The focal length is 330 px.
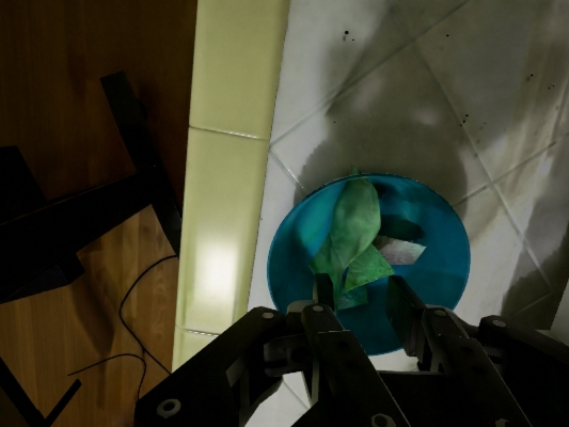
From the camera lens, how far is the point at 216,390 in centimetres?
8.0

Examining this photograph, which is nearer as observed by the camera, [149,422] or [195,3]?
[149,422]

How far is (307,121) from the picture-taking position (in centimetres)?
21.3

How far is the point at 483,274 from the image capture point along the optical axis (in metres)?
0.244

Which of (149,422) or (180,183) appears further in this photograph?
(180,183)

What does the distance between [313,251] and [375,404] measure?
0.552ft

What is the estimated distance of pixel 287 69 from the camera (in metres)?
0.204

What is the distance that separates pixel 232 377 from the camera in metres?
0.092

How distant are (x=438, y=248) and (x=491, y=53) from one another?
0.125 metres

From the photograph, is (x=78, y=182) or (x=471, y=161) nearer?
(x=471, y=161)

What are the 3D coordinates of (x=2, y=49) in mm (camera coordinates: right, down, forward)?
(-882, -514, 1043)

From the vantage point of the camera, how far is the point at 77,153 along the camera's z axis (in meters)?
1.136

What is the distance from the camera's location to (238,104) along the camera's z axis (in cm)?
20.6

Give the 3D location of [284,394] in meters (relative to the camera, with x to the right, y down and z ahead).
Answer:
(0.000, 0.156, 0.282)

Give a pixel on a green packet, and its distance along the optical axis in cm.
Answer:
(360, 241), 20.3 cm

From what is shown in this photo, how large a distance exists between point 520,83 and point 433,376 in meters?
0.201

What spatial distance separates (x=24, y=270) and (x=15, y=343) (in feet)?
4.118

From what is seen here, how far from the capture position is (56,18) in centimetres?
101.3
